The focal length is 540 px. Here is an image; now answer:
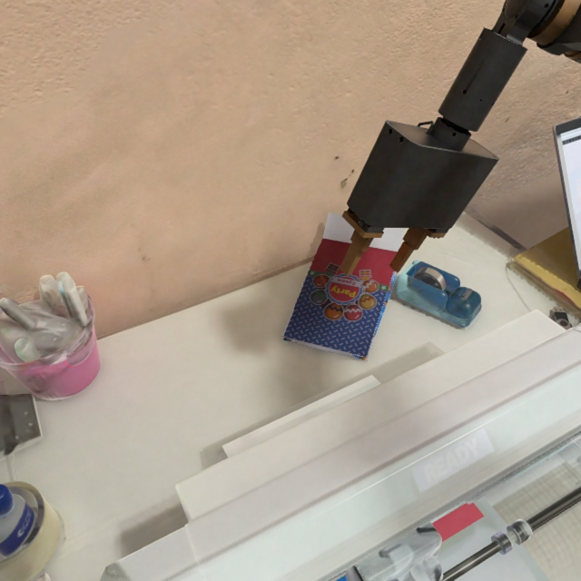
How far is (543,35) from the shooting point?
0.45 m

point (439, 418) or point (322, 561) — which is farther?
point (439, 418)

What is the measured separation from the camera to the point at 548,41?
453 millimetres

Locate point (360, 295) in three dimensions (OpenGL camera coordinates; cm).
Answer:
(10.2, -0.7, -77.8)

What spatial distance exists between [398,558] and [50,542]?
0.36 meters

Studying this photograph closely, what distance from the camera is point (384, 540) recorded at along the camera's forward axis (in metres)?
0.42

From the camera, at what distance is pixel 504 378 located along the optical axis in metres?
0.51

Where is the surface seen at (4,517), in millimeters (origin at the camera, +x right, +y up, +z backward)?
(-277, -220, -519)

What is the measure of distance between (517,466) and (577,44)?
0.35 m

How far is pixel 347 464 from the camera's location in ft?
1.49

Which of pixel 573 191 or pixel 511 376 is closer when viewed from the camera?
pixel 511 376

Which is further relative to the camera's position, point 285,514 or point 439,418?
point 439,418

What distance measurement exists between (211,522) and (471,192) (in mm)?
403

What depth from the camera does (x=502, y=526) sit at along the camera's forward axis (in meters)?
0.52

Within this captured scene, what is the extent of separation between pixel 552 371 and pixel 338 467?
22.4 cm

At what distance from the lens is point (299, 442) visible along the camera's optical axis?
48.5cm

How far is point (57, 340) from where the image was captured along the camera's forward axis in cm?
64.4
